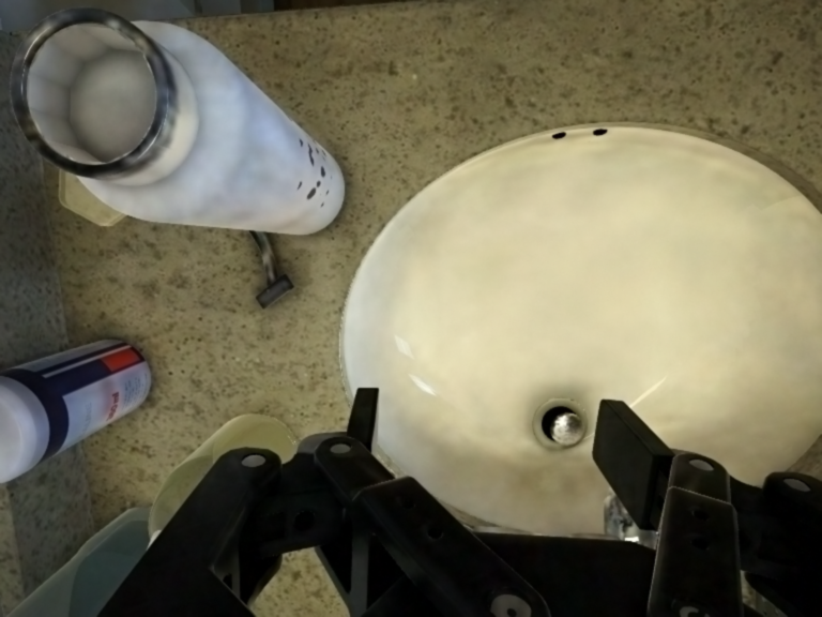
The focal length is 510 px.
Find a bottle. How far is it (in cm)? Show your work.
Position in the image: (82, 400)
Opposite edges: (38, 360), (83, 438)
Apparent size = sqrt((83 - 38)**2 + (438 - 360)**2) = 90 px
Actual size ~ 6.1 cm
Distance = focal length * actual size / apparent size = 510 * 6.1 / 90 = 34.6 cm
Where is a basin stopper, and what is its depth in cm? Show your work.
Position in the image: (565, 434)
Opposite edges: (550, 429), (584, 429)
Apparent size = 584 - 550 = 34 px
Actual size ~ 3.7 cm
Distance = focal length * actual size / apparent size = 510 * 3.7 / 34 = 55.5 cm
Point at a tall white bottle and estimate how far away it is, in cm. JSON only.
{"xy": [286, 168], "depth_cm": 24.0}
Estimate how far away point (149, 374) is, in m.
0.421
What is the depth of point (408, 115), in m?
0.393
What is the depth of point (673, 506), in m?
0.096
